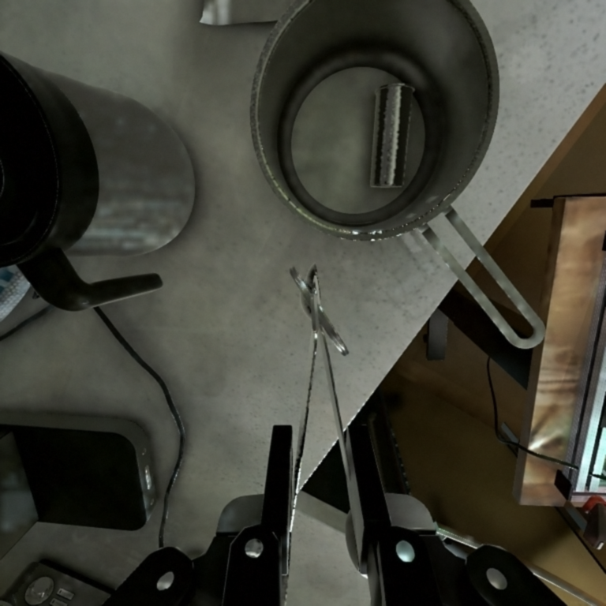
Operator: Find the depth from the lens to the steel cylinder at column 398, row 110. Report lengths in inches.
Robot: 10.6
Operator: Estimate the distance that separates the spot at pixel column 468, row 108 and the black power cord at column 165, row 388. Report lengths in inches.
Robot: 16.9
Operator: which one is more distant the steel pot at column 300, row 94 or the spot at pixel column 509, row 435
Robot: spot at pixel column 509, row 435
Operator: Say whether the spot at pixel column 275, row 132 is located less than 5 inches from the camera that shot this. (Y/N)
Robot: N
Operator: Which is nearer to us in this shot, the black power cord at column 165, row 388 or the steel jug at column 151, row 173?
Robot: steel jug
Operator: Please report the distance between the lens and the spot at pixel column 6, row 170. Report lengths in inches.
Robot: 7.1
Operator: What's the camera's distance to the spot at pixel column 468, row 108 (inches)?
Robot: 9.4
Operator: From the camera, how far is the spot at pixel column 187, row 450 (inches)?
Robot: 17.7
